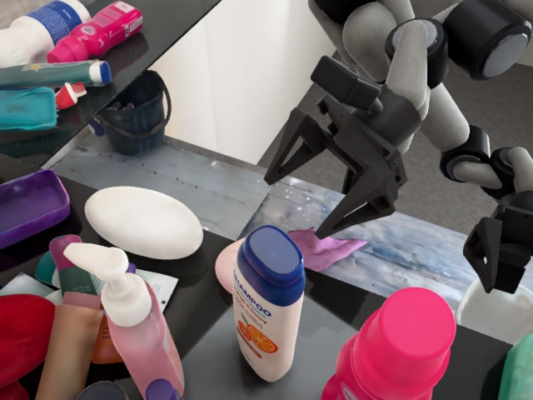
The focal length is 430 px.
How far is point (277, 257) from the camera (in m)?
0.269
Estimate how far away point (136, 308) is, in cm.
28.2
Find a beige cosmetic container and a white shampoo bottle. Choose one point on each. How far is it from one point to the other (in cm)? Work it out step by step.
Beige cosmetic container: at (79, 328), depth ≈ 36.5 cm
White shampoo bottle: at (271, 333), depth ≈ 31.4 cm
Difference in the image plane ≈ 16.2 cm
Depth difference = 36.5 − 31.4 = 5.1 cm
Distance = √(difference in the image plane² + depth difference²) = √(16.2² + 5.1²) = 17.0 cm
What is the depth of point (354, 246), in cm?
82.5
